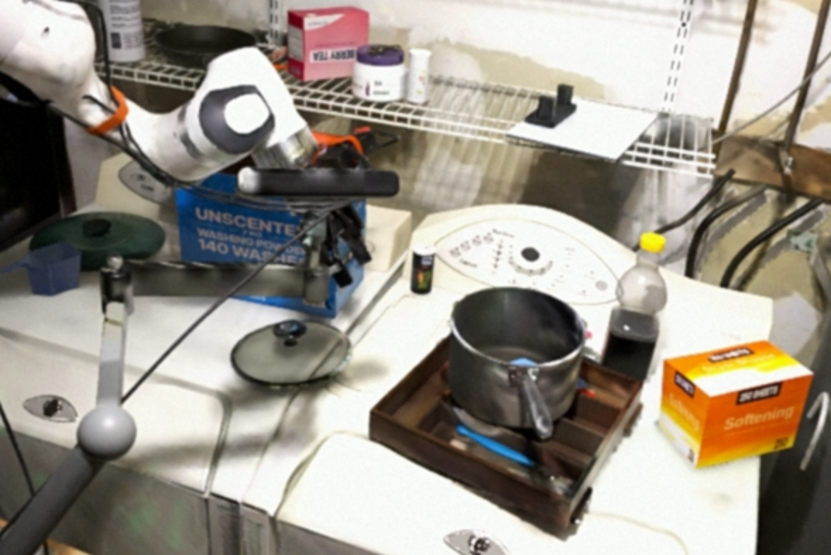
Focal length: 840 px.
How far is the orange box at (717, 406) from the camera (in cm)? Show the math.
Physical size: about 21.6 cm
Edges: (658, 418), (808, 389)
Size in pixels = sqrt((808 - 658)^2 + (418 - 389)^2) = 153 px
Distance = focal length * physical size / size in pixels = 840 * 21.6 / 153 = 118.6 cm
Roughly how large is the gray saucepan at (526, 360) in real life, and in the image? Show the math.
Physical size: about 18.1 cm
Edges: (450, 344), (578, 372)
Size in pixels = sqrt((578 - 450)^2 + (372 - 344)^2) = 131 px
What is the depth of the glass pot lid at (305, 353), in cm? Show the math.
Physical size: about 19.5 cm
Edges: (230, 353), (352, 353)
Size in pixels = 352 - 230 = 122 px
Distance = focal length * physical size / size in pixels = 840 * 19.5 / 122 = 134.3 cm
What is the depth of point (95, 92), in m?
1.034
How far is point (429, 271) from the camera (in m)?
1.541
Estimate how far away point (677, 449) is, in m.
1.238
